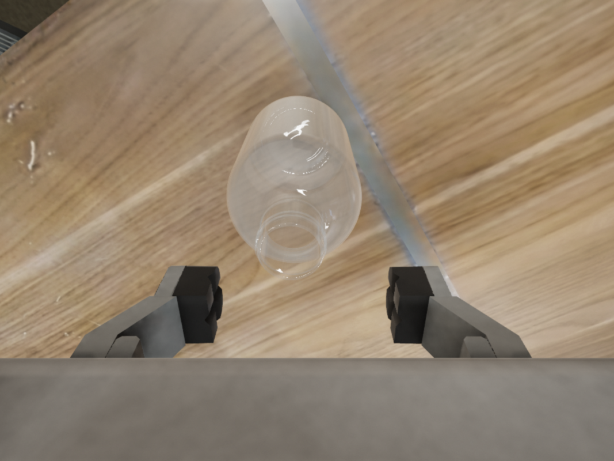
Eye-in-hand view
Which one's further back, the surface at x=583, y=412 or the clear bottle near x=304, y=215?
clear bottle near x=304, y=215

What's the camera's distance to the surface at x=205, y=333 (centimetres)? Digits only.
12.6

What margin of depth does the surface at x=163, y=180 have over the surface at x=317, y=436 (centimetres)? Digits only.
22.3

